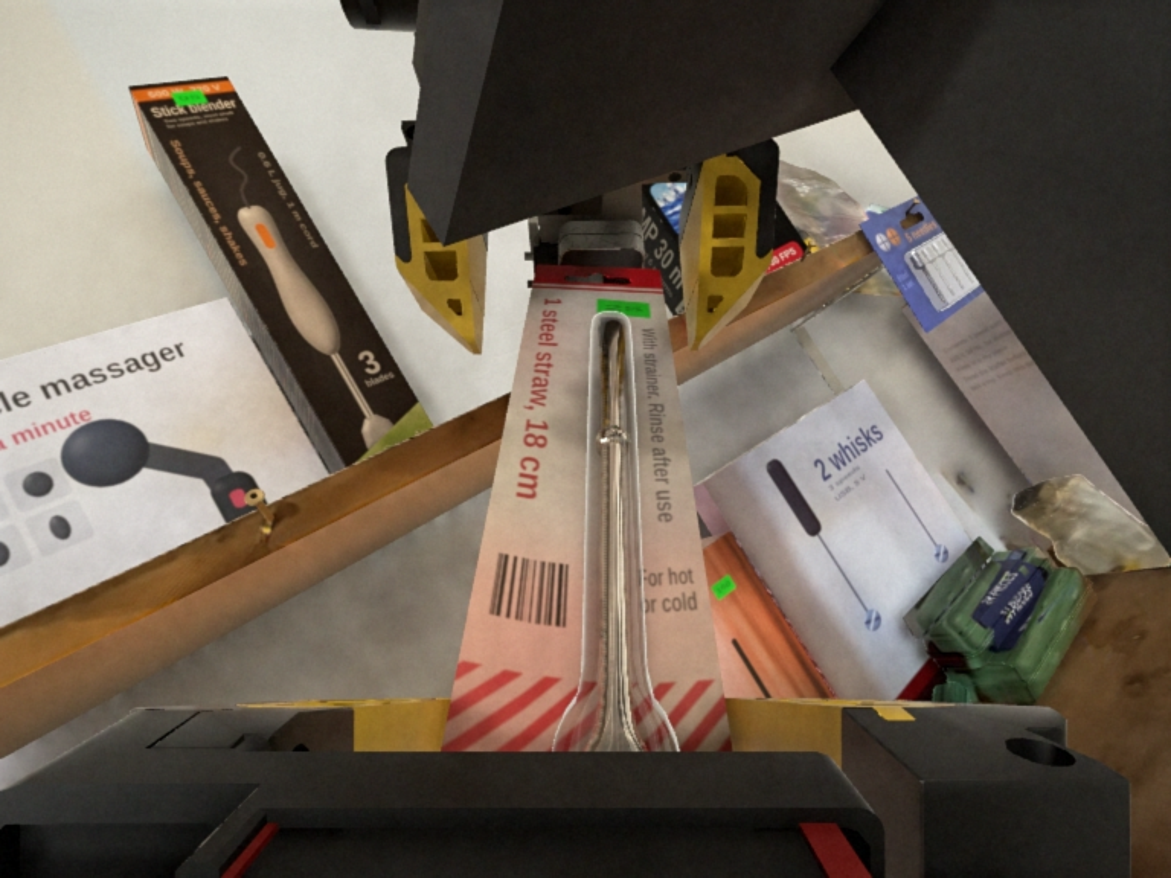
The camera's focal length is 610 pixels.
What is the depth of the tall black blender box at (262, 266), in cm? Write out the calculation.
Real size ~ 8.4 cm
Endpoints: (226, 288), (319, 234)
Size in the image = sqrt((319 - 226)**2 + (288 - 234)**2) = 108 px
Depth = focal length * real size / size in the image = 610 * 8.4 / 108 = 47.4 cm
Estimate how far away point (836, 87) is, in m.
0.13
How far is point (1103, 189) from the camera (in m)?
0.10
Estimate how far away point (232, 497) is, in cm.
40.2
